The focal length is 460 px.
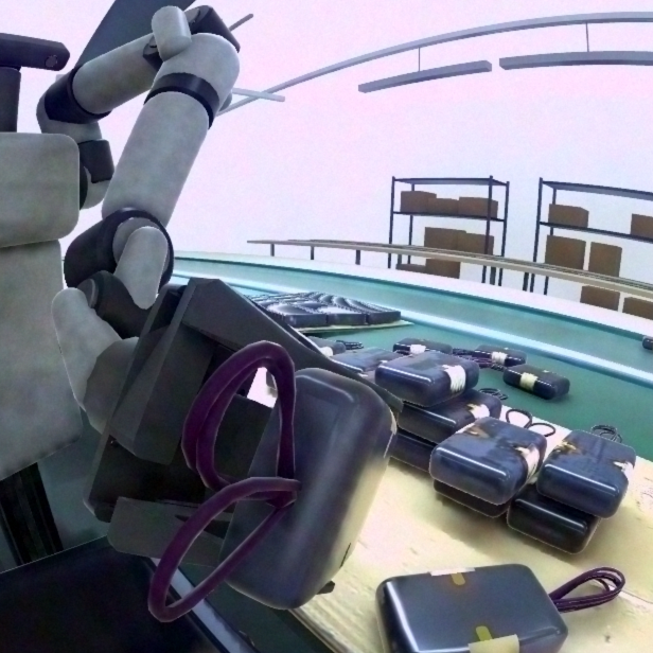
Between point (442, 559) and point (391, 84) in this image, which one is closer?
point (442, 559)

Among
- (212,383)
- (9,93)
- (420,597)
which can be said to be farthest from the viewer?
(9,93)

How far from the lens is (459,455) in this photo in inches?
10.42

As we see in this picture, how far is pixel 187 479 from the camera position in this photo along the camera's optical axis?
0.642 feet

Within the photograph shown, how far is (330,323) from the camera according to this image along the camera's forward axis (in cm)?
88.9

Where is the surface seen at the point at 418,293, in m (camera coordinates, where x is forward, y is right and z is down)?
(1.444, 0.292, -0.111)

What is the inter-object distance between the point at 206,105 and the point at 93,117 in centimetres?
29.0

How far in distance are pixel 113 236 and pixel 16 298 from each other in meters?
0.301

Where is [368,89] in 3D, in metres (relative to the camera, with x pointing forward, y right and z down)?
(1.715, 0.164, -0.987)

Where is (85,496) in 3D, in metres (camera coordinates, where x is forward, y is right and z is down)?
(0.158, -0.099, 0.065)

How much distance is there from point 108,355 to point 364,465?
6.03 inches

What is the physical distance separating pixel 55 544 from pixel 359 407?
780 mm

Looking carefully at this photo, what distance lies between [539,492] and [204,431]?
0.269 meters

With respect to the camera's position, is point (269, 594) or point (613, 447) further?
point (613, 447)

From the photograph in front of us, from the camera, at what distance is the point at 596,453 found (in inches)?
10.39

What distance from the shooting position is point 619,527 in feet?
0.836

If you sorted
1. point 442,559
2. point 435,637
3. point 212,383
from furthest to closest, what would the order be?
1. point 442,559
2. point 435,637
3. point 212,383

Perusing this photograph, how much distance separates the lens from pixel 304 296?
1.141 m

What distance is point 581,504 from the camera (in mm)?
232

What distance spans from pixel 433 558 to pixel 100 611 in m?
0.283

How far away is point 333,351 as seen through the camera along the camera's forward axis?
505 millimetres

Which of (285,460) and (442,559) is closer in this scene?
(285,460)

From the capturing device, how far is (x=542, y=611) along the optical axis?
0.530ft
